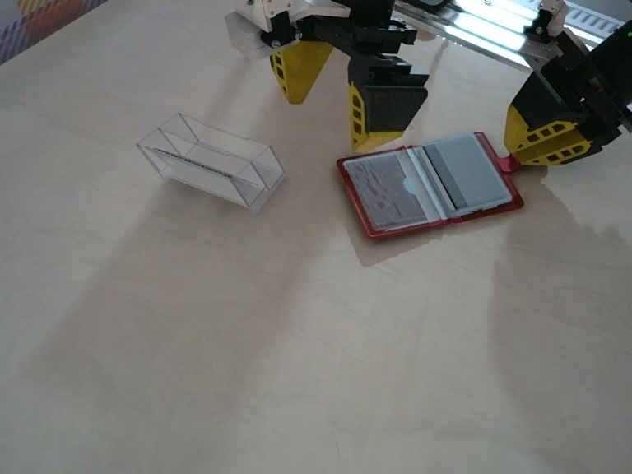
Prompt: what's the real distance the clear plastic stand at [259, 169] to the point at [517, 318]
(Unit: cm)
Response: ~25.4 centimetres

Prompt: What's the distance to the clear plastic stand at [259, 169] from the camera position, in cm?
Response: ~71.2 centimetres

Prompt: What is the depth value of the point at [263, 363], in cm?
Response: ~63.3 centimetres

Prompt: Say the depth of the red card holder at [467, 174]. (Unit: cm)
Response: ~74.1 centimetres

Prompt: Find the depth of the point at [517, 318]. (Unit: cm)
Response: ~64.6 centimetres

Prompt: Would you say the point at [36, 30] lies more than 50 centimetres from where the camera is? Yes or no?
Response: yes

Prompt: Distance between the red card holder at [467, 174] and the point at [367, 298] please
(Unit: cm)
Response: ~16.3 centimetres

